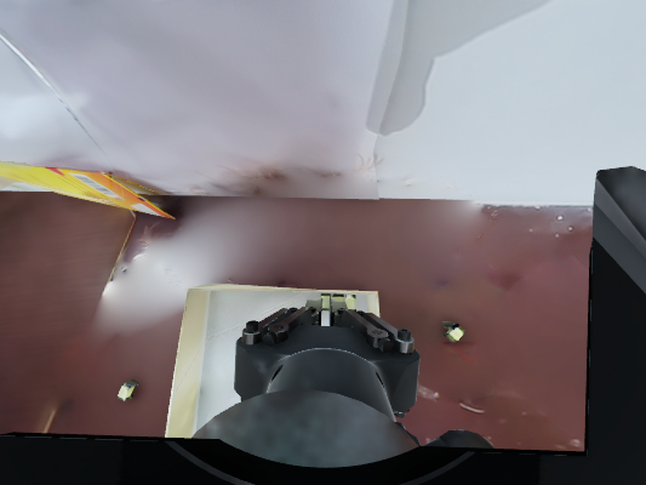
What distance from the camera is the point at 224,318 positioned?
0.777 ft

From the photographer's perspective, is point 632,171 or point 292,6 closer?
point 632,171

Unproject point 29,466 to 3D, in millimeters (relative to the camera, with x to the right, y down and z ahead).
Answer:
(-15, 12, 12)

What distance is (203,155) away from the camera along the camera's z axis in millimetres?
183

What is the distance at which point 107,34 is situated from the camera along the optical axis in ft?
0.32

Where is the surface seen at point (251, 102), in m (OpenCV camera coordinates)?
(-0.040, -0.078, 0.131)

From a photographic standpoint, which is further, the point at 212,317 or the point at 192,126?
the point at 212,317

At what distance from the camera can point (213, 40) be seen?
100 mm

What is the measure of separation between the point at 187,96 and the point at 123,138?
0.233 feet

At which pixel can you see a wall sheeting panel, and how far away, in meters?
(206,175), 0.219 meters

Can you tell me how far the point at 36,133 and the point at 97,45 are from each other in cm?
9.5

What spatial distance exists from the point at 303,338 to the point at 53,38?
0.18 meters

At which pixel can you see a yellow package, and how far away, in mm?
(75, 186), 218 mm

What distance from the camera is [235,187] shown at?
25.0 centimetres

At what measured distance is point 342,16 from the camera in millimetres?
93

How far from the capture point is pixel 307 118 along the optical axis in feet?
0.47

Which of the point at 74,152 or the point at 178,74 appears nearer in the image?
the point at 178,74

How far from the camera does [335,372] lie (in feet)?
0.25

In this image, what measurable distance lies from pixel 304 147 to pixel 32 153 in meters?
0.19
